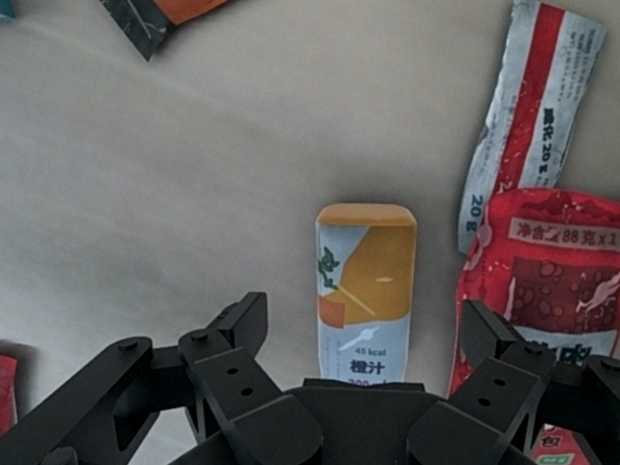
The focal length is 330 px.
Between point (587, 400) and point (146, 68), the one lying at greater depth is point (146, 68).
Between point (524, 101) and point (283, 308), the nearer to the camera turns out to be point (524, 101).
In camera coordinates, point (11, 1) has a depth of 22.7 cm.
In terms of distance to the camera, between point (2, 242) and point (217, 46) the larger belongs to point (2, 242).
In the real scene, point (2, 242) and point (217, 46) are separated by 21.6 cm, point to point.
